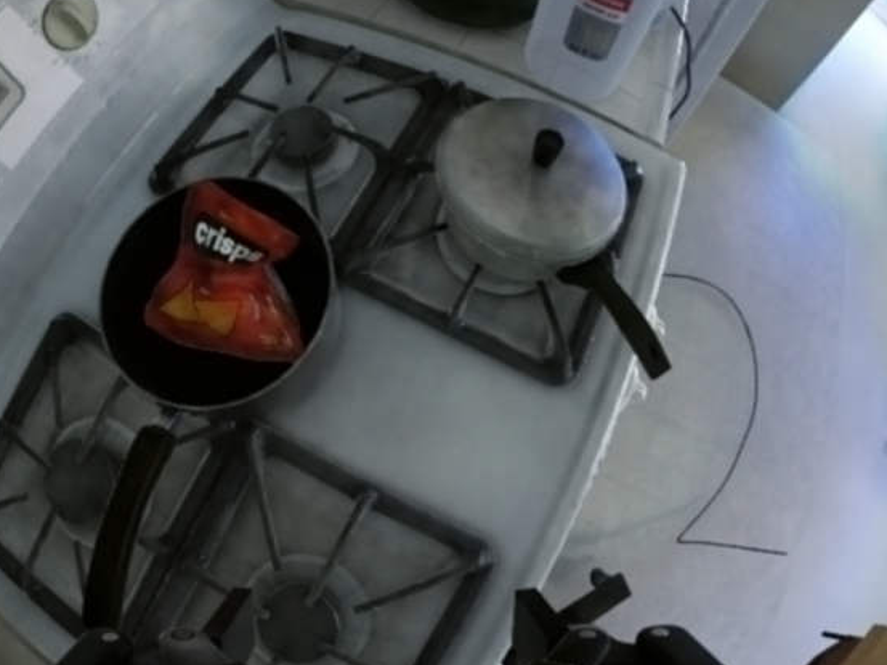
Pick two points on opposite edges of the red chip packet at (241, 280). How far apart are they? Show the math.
Physical span: about 10.8 cm
Endpoints: (217, 350), (265, 216)
Span in the image = sqrt((265 - 217)^2 + (350 - 216)^2) = 142 px
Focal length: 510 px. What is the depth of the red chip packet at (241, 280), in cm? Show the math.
Distance from the camera = focal length * physical span / span in the image = 510 * 10.8 / 142 = 38.8 cm
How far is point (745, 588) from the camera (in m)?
1.15
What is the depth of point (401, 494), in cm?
39.5
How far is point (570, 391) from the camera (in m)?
0.42
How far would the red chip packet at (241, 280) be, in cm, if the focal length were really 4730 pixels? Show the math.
Distance from the camera = focal length * physical span / span in the image = 4730 * 10.8 / 142 = 359.7 cm
